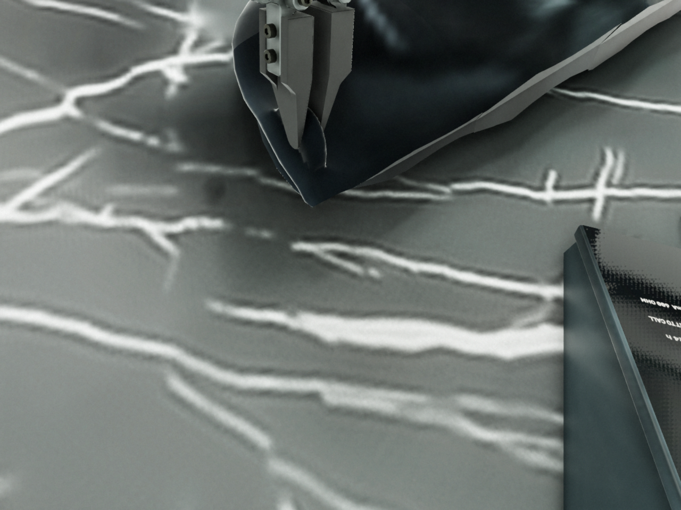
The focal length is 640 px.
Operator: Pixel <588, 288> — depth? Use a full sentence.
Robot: From the viewpoint of this photo, pixel <588, 288> is 0.324 m away.
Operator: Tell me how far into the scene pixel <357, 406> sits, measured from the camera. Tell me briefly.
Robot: Pixel <357, 406> lies at roughly 0.304 m from the camera.
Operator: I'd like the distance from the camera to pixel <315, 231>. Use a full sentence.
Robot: As far as I can tell, pixel <315, 231> is 0.341 m from the camera.
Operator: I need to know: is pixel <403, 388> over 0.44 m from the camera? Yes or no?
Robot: no
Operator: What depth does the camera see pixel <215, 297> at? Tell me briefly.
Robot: The range from the camera to pixel <215, 297> is 0.315 m.
